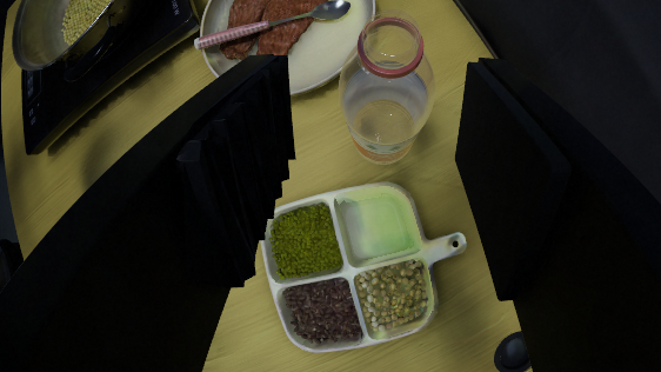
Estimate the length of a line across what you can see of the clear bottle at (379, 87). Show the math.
Actual size ≈ 5.6 cm
Edge pixels: (339, 87), (435, 87)
Apparent size = 435 − 339 = 96 px
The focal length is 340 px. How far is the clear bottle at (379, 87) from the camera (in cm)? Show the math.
Distance = focal length × actual size / apparent size = 340 × 5.6 / 96 = 19.8 cm
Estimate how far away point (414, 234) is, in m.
0.339
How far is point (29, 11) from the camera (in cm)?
27.8
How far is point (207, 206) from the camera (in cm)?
4.0
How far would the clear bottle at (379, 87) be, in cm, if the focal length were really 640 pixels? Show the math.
Distance = focal length × actual size / apparent size = 640 × 5.6 / 96 = 37.3 cm
